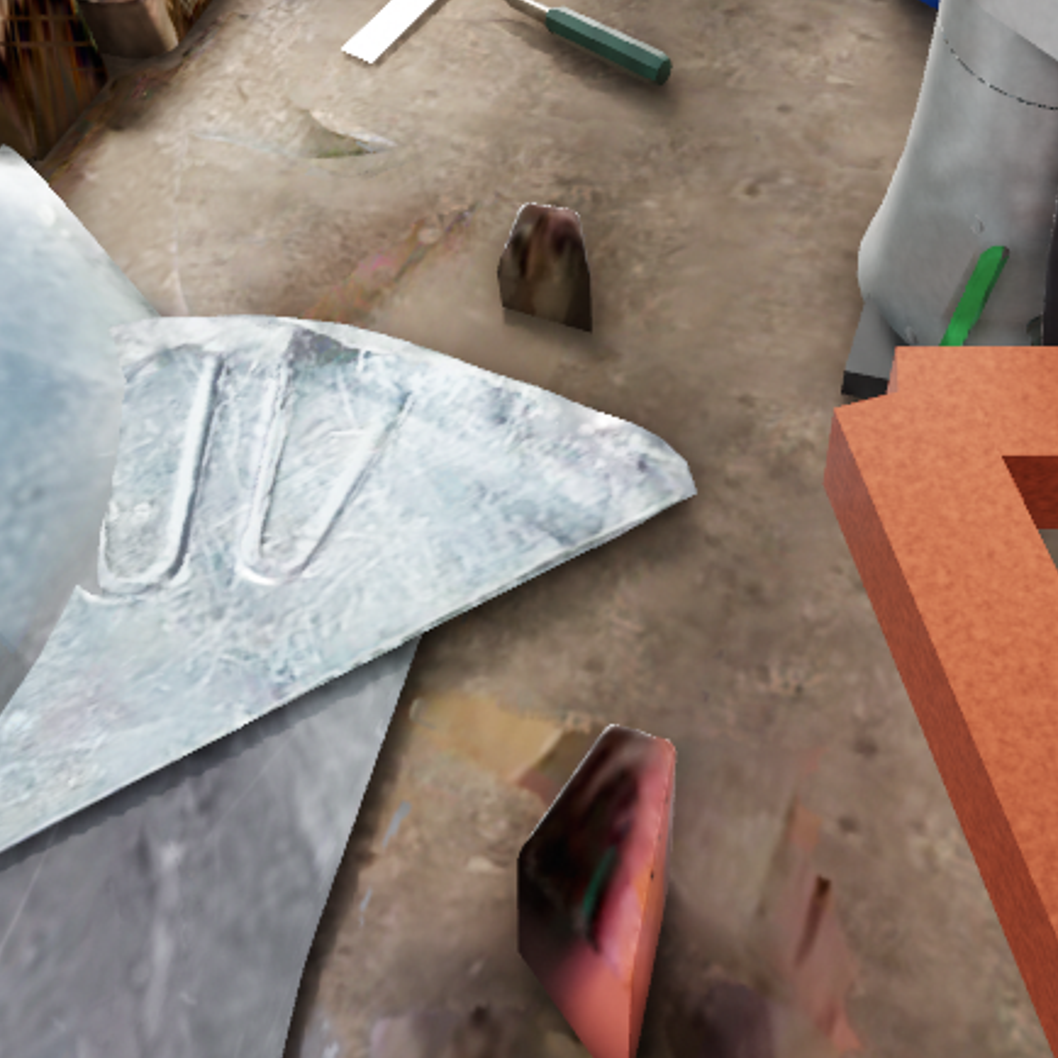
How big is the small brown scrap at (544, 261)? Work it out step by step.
Actual size ≈ 5.9 cm
Endpoints: (544, 205), (544, 318)
Size in the image = 318 − 205 = 113 px
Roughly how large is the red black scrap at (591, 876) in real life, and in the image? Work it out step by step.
Actual size ≈ 11.8 cm
Endpoints: (565, 1019), (620, 726)
Size in the image = √((620 − 565)² + (1019 − 726)²) = 298 px
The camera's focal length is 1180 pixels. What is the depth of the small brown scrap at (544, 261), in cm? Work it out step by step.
Depth = focal length × actual size ÷ size in the image = 1180 × 5.9 ÷ 113 = 61.6 cm
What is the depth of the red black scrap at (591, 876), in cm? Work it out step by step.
Depth = focal length × actual size ÷ size in the image = 1180 × 11.8 ÷ 298 = 46.7 cm
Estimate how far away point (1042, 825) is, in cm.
33.3
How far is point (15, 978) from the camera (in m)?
0.482
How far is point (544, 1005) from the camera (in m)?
0.473
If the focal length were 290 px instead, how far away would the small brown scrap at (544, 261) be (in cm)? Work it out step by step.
Depth = focal length × actual size ÷ size in the image = 290 × 5.9 ÷ 113 = 15.1 cm
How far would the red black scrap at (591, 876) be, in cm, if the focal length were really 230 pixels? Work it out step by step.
Depth = focal length × actual size ÷ size in the image = 230 × 11.8 ÷ 298 = 9.1 cm
